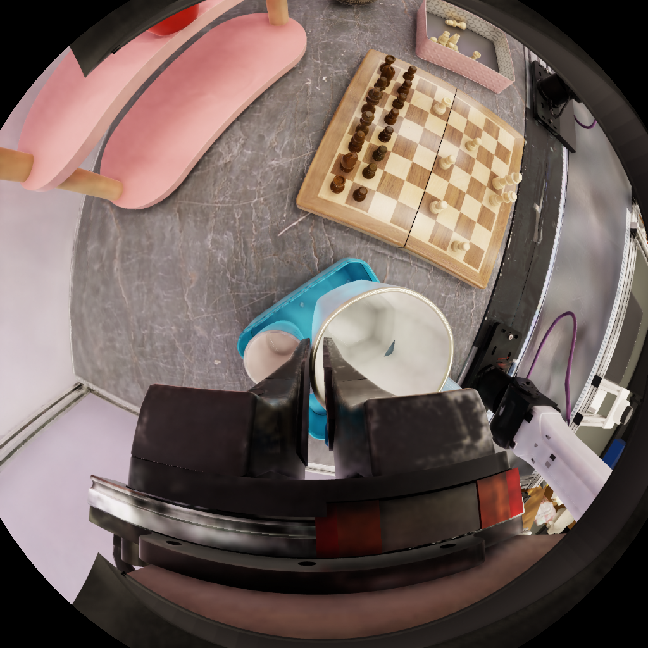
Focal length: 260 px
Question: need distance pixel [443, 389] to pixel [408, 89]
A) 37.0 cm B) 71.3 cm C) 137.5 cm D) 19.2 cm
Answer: A

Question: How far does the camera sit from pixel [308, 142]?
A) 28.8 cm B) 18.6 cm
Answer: A

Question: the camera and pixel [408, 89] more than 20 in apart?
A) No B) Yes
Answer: A

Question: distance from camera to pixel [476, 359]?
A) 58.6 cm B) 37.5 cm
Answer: B

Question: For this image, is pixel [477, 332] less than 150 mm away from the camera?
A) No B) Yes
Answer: A

